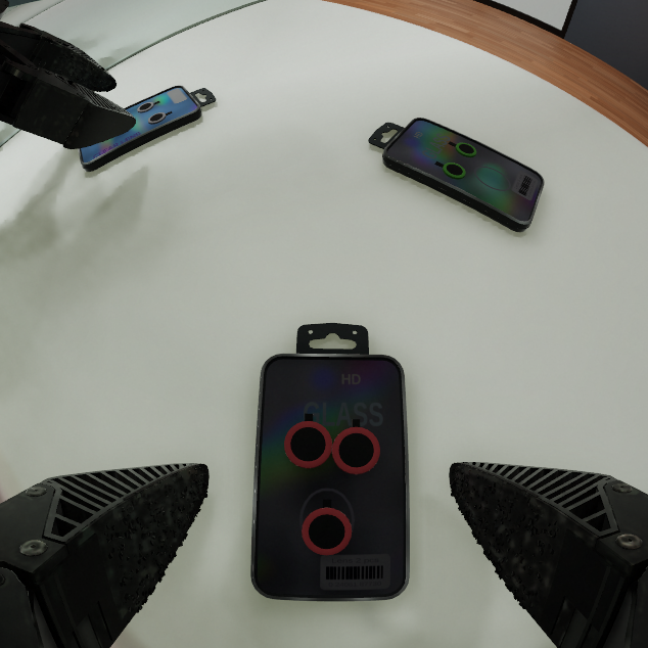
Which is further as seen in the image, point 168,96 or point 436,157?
point 168,96

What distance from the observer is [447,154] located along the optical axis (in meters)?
0.200

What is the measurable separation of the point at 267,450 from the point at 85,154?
0.231m

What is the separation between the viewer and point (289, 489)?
0.405 ft

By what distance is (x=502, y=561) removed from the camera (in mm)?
75

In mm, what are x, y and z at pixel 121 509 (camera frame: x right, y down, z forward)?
(-42, 38, 65)

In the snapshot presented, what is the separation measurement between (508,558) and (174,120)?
11.14 inches

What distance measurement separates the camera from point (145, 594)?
6.6 centimetres

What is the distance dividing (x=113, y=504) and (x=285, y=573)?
7.3cm

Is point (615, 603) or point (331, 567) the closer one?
point (615, 603)

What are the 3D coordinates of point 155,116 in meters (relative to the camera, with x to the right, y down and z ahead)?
(-0.118, -0.146, 0.221)

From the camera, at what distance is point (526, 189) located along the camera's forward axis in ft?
0.623

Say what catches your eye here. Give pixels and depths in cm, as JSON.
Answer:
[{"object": "blue shiny packet", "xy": [157, 111], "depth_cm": 22.6}]

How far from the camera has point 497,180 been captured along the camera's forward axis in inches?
7.55

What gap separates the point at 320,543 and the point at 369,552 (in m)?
0.017

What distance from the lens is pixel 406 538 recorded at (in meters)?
0.114

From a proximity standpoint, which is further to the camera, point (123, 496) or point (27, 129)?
point (27, 129)

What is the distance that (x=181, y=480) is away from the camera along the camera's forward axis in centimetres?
9.3
